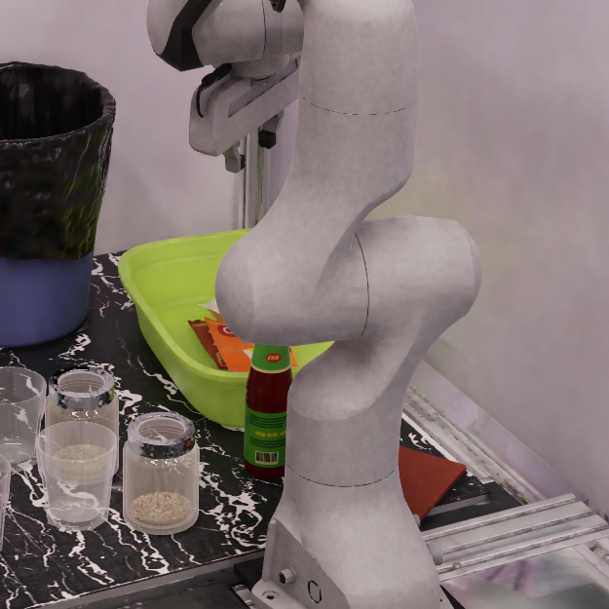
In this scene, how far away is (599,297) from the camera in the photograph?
2.687m

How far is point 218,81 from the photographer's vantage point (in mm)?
2808

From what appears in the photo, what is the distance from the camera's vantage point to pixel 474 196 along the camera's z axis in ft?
9.443

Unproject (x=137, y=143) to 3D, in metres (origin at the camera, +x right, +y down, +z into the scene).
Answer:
(-0.209, -0.202, 3.238)

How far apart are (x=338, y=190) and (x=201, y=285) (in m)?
0.821

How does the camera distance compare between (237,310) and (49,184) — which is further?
(49,184)

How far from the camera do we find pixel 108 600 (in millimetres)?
2566

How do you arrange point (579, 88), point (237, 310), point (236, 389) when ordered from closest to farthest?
point (237, 310) < point (579, 88) < point (236, 389)

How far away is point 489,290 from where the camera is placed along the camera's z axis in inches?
113.67

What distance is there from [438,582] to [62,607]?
0.375 meters

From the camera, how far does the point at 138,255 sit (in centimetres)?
307.3

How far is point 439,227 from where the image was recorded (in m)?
2.422

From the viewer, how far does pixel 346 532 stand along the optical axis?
246.9cm

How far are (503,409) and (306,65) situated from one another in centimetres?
72.6

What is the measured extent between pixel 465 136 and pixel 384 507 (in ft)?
1.804

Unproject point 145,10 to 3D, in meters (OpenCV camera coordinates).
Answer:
(-0.195, -0.361, 3.162)

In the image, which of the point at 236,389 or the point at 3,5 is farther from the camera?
the point at 3,5
